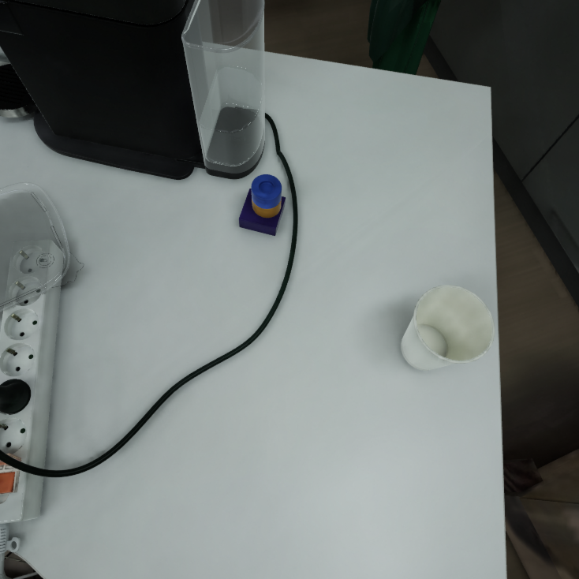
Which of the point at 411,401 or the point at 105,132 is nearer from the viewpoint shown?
the point at 411,401

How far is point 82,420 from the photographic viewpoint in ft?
1.797

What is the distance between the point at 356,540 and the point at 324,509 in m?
0.047

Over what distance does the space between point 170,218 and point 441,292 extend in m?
0.379

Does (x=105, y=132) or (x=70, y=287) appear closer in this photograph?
(x=70, y=287)

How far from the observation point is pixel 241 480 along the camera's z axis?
533 millimetres

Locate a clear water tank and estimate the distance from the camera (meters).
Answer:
[233,79], 0.511 meters

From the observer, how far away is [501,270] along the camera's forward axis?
1.481 meters

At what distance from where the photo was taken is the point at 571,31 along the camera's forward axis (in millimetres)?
1170

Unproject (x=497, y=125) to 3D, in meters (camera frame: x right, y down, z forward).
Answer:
(0.698, -0.550, 1.533)

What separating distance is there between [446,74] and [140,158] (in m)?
1.456

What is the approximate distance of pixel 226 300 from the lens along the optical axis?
612 millimetres

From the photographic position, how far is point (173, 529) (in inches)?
20.12

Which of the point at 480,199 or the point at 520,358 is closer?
the point at 480,199

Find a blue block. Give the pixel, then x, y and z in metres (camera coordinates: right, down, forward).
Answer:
(262, 196), at (-0.035, -0.121, 0.592)

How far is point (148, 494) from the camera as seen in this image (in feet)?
1.714

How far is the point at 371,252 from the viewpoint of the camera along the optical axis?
0.650 meters

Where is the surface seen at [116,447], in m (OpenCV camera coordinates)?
(-0.190, 0.173, 0.508)

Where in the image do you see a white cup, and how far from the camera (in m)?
(434, 334), 0.603 m

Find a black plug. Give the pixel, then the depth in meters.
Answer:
[5, 394], 0.483 meters

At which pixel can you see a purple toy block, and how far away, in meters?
(265, 225), 0.630 meters

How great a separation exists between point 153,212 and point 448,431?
0.489m
